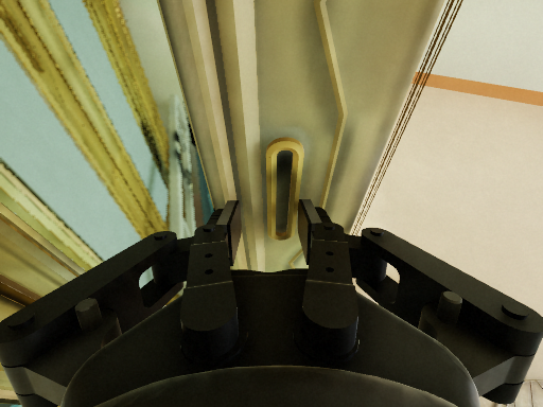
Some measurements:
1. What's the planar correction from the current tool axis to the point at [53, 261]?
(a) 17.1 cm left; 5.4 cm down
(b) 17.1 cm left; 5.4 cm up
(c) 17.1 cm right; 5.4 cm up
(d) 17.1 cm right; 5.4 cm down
a
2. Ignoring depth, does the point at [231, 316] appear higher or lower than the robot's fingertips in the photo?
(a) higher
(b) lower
b
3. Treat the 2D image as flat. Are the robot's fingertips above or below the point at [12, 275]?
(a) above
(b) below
a
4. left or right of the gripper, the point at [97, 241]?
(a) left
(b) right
a
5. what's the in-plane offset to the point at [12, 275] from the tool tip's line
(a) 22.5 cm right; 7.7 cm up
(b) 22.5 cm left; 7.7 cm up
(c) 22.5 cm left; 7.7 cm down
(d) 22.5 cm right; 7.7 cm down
c
